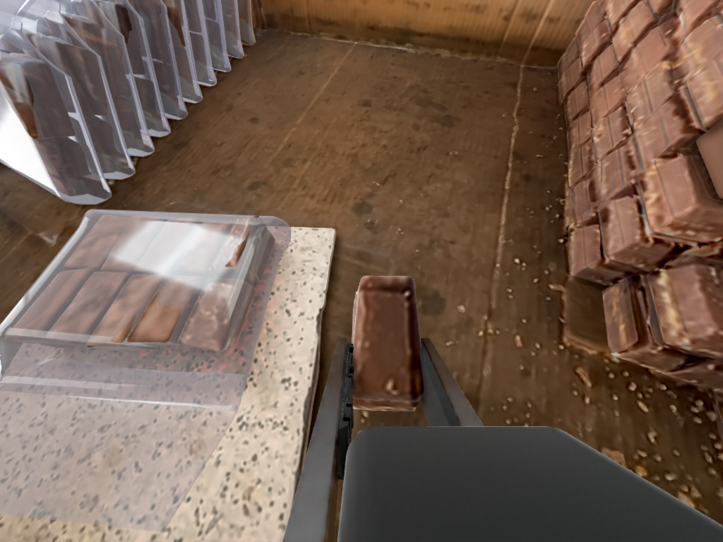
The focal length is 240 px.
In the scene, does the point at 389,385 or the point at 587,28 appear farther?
the point at 587,28

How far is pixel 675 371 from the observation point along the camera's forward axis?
0.536 feet

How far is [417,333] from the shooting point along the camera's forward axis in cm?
10.7

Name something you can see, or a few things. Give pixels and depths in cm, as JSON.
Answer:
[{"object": "brown block", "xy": [391, 358], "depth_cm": 10.1}, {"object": "translucent packaging", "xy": [193, 25], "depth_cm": 32.0}]

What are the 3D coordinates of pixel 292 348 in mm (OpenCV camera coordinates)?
(-51, 58, 180)

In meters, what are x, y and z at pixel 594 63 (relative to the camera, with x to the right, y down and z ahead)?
(0.267, -0.238, 0.276)

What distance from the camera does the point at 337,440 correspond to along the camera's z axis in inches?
2.72

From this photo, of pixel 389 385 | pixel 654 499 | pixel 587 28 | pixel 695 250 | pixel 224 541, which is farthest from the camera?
pixel 587 28

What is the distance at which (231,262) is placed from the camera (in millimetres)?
174

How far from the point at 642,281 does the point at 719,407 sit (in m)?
0.090

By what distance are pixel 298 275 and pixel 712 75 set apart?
1.001 feet

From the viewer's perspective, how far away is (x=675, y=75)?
182 millimetres

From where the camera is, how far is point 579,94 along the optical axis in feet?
0.942

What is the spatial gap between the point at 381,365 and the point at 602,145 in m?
0.293

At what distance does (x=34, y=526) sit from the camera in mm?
137

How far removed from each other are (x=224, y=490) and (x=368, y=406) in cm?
11.5

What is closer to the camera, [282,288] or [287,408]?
[287,408]

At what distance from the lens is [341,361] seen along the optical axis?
95mm
